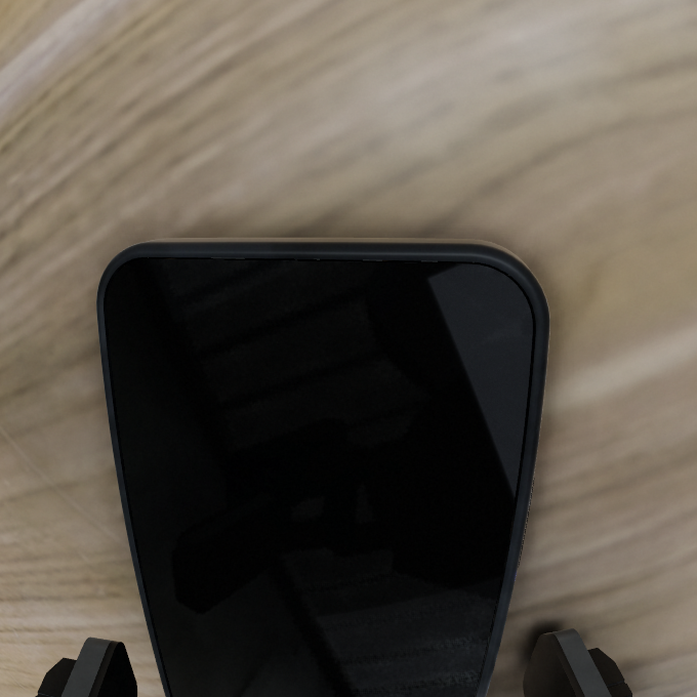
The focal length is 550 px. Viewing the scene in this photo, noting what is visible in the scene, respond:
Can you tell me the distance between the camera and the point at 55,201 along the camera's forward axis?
0.331 feet

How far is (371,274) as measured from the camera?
0.080 metres

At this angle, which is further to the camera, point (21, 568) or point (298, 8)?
point (21, 568)

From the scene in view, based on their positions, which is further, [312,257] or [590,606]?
[590,606]

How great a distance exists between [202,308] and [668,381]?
0.270ft

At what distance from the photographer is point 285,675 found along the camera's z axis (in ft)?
0.353

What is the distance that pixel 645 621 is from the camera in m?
0.101

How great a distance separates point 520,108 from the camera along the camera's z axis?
78 millimetres

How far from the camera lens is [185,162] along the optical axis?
9.3 cm

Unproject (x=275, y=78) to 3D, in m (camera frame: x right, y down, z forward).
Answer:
(-0.012, -0.046, 0.085)

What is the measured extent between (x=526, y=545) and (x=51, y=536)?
122 mm

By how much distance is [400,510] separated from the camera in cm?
9.0

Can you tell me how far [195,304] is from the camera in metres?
0.088

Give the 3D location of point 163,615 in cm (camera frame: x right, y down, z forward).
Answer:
(-4.1, 6.3, 11.1)

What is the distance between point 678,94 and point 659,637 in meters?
0.114

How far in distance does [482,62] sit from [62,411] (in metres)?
0.116

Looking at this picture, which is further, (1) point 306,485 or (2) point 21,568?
(2) point 21,568
